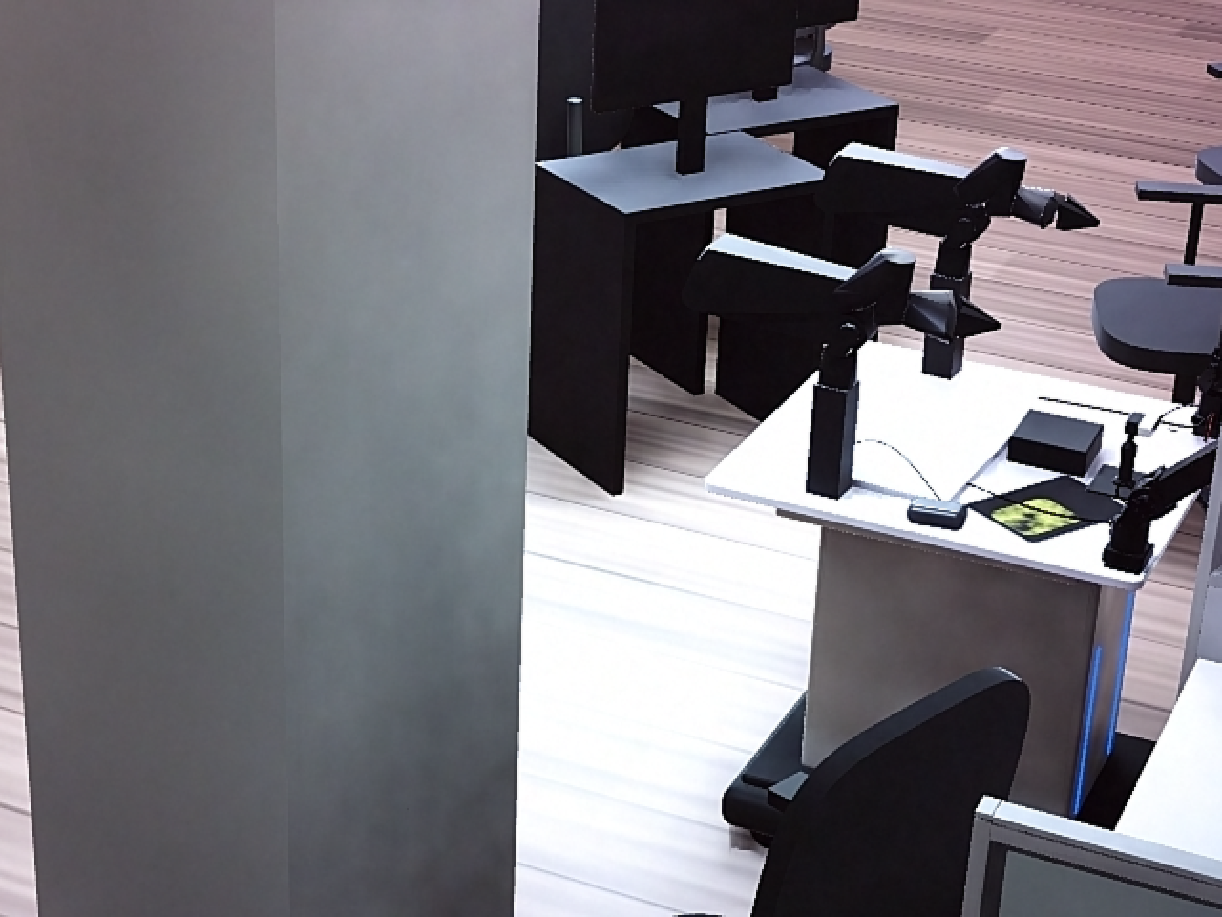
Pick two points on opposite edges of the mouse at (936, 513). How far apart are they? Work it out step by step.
Real span ≈ 10.0 cm
Edges: (907, 508), (968, 519)
Span in the image = √((968 − 907)² + (519 − 508)²) = 62 px
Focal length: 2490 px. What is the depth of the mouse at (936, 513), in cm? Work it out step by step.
Distance from the camera = focal length × real span ÷ span in the image = 2490 × 10.0 ÷ 62 = 401.6 cm
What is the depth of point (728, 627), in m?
5.359
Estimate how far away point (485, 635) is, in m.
3.356
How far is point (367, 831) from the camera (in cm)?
318.0
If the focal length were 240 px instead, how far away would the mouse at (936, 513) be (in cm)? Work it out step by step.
Distance from the camera = focal length × real span ÷ span in the image = 240 × 10.0 ÷ 62 = 38.7 cm
